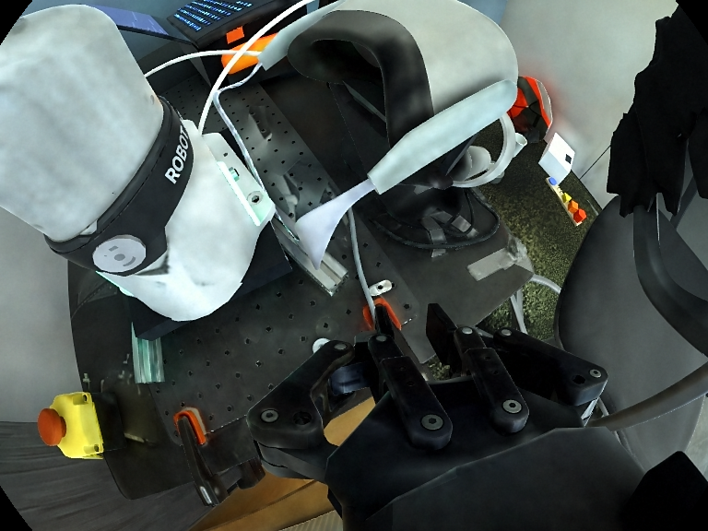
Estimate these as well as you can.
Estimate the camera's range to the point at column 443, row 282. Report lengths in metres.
0.295
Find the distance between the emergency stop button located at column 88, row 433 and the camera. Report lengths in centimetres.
17.4
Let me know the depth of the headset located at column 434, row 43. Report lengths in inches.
5.2
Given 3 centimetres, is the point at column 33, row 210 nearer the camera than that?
no
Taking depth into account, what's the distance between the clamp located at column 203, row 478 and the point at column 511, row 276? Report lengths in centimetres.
38.4
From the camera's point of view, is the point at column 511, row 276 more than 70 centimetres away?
no
